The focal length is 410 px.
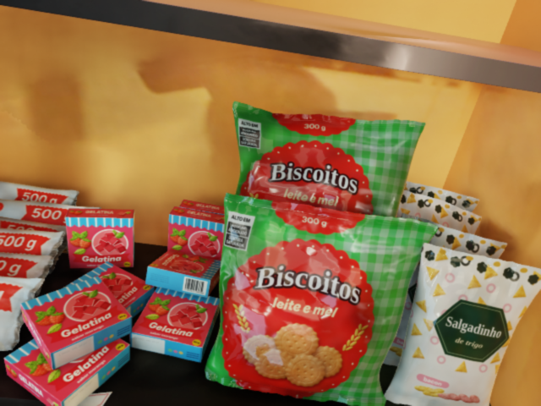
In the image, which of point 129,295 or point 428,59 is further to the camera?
point 129,295

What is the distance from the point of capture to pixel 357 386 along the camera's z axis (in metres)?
0.439

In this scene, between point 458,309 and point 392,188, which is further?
point 392,188

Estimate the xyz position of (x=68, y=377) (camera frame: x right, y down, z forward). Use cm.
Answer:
(-20.7, 17.8, 41.4)

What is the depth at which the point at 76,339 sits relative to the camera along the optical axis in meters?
0.425

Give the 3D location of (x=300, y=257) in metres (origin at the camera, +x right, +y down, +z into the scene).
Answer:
(0.033, 0.059, 0.439)

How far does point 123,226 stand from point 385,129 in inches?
14.99

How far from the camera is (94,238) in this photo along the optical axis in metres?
0.580

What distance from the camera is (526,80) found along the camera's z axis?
270mm

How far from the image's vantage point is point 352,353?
16.96 inches

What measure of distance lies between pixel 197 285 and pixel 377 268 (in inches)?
9.60

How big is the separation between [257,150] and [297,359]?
239 millimetres

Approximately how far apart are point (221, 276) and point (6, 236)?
0.324 meters

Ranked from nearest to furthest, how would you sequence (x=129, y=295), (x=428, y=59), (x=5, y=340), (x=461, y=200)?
(x=428, y=59), (x=5, y=340), (x=129, y=295), (x=461, y=200)

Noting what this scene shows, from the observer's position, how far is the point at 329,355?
0.427 m

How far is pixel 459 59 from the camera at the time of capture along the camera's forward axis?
263 mm

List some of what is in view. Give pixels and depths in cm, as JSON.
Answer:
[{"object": "pink box", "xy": [112, 238], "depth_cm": 58.7}, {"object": "white snack bag", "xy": [434, 355], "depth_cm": 44.1}]

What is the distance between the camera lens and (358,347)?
429 millimetres
